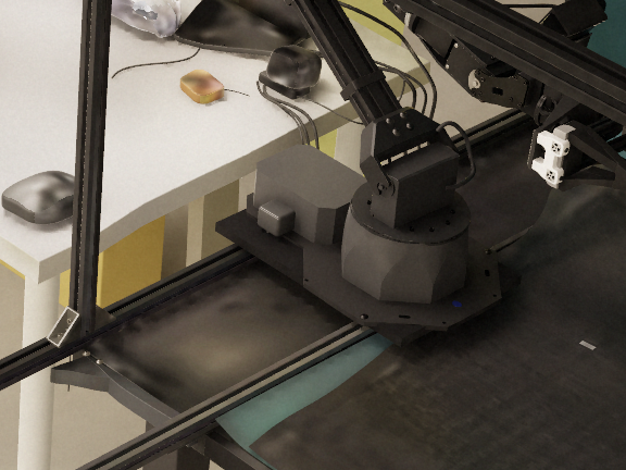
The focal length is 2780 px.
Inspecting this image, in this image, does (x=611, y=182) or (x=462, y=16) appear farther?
(x=611, y=182)

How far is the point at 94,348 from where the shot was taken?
2761mm

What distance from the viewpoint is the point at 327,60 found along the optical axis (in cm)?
282.1

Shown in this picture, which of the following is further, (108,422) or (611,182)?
(108,422)

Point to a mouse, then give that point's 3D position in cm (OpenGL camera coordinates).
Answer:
[36, 189], at (-29.5, 4.8, -296.3)

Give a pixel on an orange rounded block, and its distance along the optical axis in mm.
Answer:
(201,89), 3217 mm

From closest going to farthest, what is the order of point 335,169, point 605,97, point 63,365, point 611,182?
point 605,97, point 611,182, point 63,365, point 335,169

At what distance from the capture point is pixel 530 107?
264.0 cm

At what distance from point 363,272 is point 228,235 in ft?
0.56

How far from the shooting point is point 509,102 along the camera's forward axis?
2.64 metres

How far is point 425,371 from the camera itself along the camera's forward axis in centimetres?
276.9

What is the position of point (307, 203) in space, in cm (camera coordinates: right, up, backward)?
(-0.6, 3.2, -288.0)

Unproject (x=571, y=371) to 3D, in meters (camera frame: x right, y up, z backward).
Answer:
(0.260, -0.137, -2.796)

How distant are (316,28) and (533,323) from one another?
37.6 centimetres

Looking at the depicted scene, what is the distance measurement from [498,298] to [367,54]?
0.28 m

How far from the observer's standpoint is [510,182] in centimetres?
310.2

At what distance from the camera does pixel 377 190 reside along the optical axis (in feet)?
9.13

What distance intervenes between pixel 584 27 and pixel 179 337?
532mm

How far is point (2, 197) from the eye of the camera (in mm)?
2972

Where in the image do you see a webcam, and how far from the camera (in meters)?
[299,77], 3.224 meters
